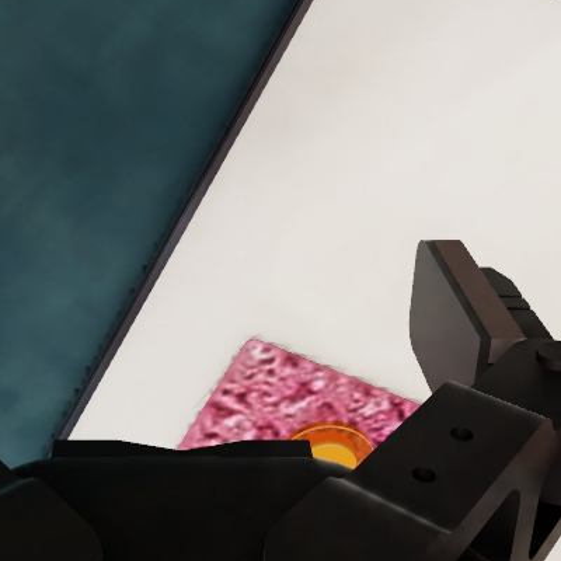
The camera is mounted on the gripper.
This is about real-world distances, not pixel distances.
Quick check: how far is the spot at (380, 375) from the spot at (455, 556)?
19.5 centimetres
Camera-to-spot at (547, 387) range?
12.5 centimetres
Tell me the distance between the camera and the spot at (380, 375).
29.1 centimetres
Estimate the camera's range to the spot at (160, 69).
23.7 centimetres
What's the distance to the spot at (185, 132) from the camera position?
24.7 centimetres
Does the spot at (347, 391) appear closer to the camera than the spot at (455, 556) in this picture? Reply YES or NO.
NO
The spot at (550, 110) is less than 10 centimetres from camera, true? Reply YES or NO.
NO
